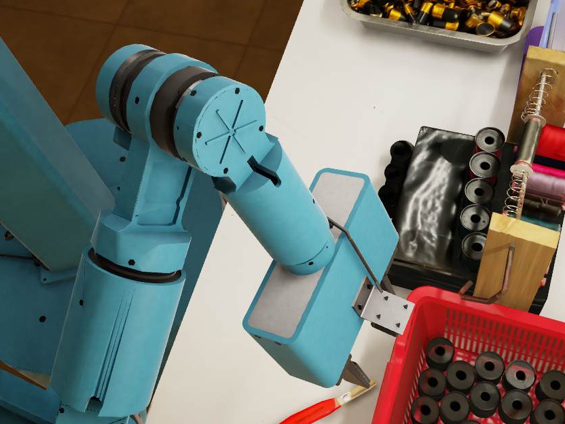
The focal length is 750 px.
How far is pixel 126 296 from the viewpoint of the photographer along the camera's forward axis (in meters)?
0.452

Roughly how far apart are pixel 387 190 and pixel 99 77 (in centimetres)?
48.5

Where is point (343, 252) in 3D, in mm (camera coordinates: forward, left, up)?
(536, -44, -29)

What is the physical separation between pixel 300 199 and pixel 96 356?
160 mm

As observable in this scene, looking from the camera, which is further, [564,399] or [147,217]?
[564,399]

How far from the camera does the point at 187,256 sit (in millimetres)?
1416

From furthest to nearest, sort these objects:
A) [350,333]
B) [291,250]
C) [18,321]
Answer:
[18,321] → [350,333] → [291,250]

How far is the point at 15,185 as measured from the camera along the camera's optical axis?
1148 mm

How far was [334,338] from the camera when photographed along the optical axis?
1.798ft

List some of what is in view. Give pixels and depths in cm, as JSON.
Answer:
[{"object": "metal tray", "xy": [429, 32], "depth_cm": 95.4}]

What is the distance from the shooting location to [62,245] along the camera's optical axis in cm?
134.1

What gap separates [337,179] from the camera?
1.854ft

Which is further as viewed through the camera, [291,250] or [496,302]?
[496,302]

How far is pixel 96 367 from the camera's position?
0.462 metres

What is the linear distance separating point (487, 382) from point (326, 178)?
0.326 metres

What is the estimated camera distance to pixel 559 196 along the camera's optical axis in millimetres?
788

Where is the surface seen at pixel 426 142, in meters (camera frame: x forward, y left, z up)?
(0.850, -0.164, 0.079)

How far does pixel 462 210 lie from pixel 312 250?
31.3cm
